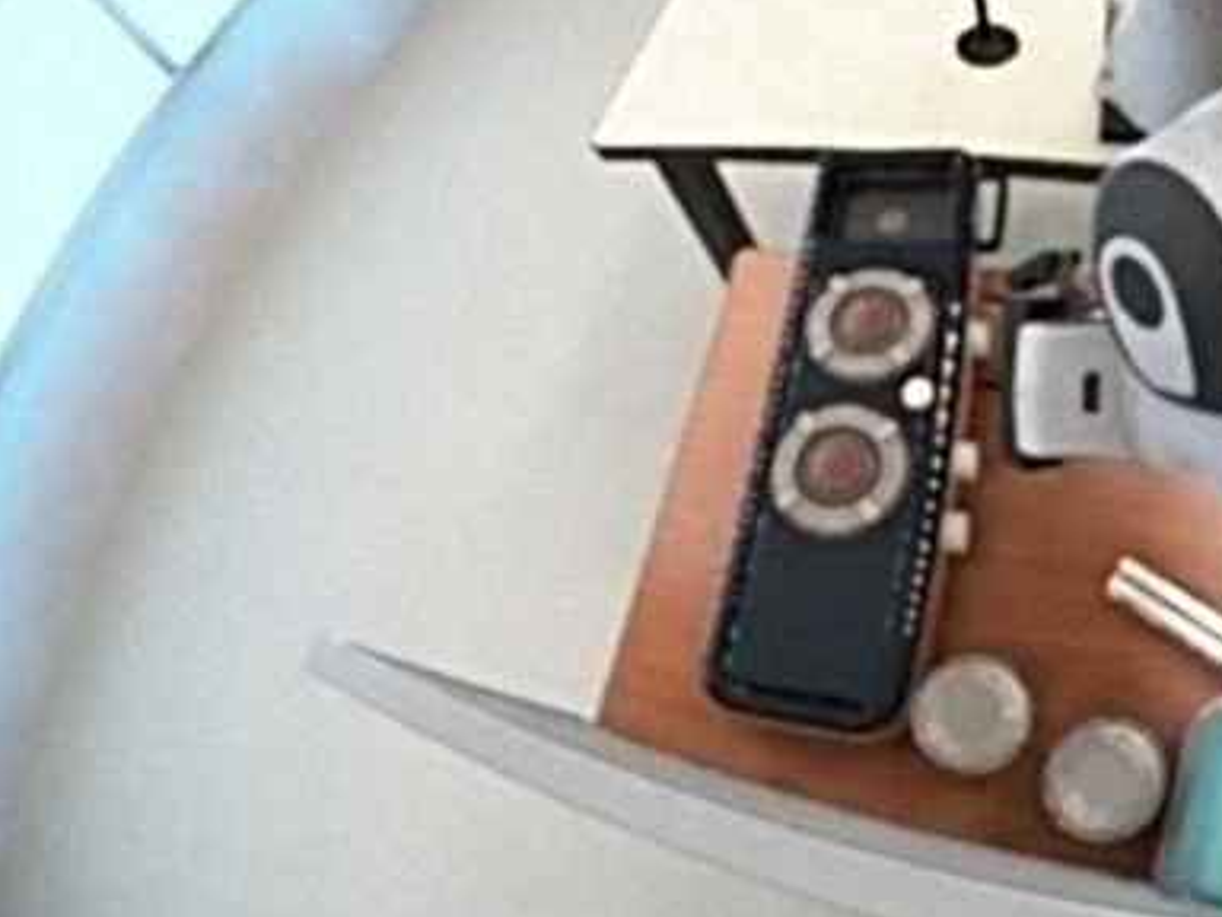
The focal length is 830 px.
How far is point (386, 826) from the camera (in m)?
1.359
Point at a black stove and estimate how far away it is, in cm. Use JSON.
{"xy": [848, 412], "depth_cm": 55.0}
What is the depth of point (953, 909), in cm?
24.5
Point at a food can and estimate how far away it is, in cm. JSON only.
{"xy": [1083, 781], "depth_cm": 37.7}
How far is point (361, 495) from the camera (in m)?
1.771
